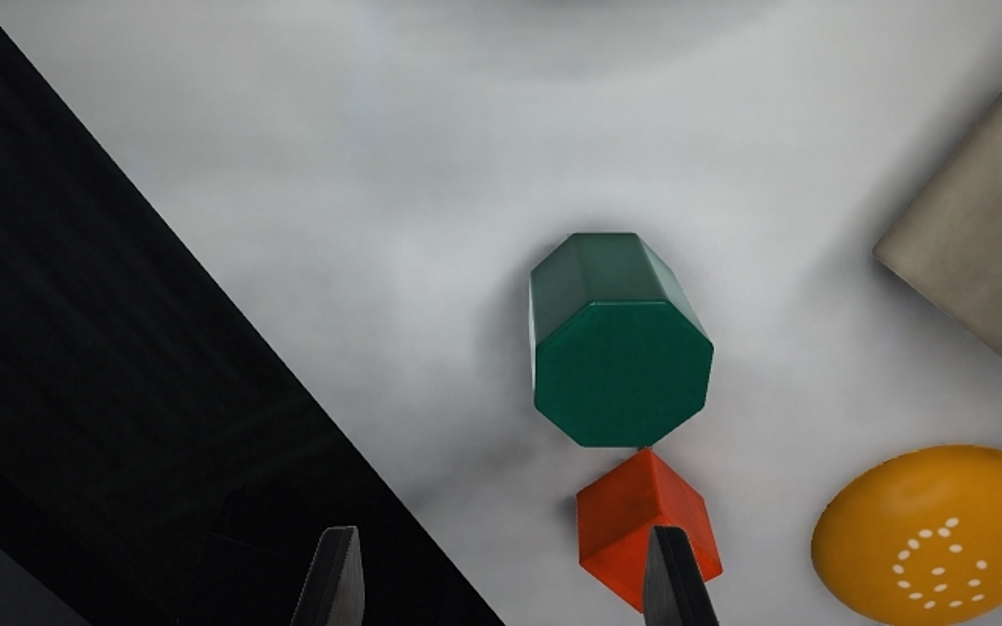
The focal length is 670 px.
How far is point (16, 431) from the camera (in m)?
1.14
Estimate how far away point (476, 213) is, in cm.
16.8
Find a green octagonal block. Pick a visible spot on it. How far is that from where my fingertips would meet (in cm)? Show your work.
Where the fingertips would meet: pixel (503, 549), depth ≈ 13.7 cm
Green octagonal block: pixel (636, 376), depth ≈ 14.2 cm
Ahead = object depth − fingertip depth = 14.2 − 13.7 = 0.5 cm
Right of the fingertips ≈ 2.8 cm
Down from the fingertips ≈ -3.5 cm
Distance = √(ahead² + right² + down²) = √(0.5² + 2.8² + (-3.5)²) = 4.5 cm
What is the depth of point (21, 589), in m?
1.13
